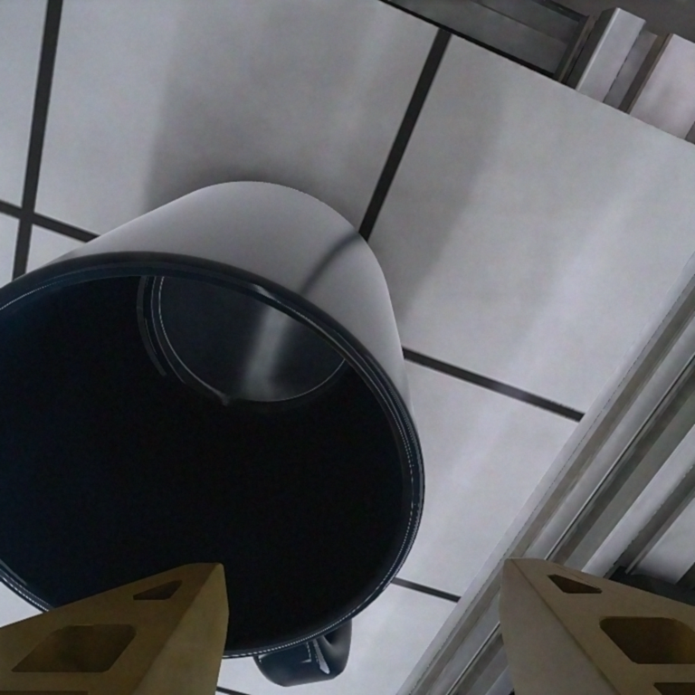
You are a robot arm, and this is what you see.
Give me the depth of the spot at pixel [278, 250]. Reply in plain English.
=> In camera coordinates, the spot at pixel [278, 250] has a depth of 9.7 cm.
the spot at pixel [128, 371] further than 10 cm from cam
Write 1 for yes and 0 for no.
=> 1
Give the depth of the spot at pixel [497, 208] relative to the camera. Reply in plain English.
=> The distance between the lens and the spot at pixel [497, 208] is 16.7 cm.
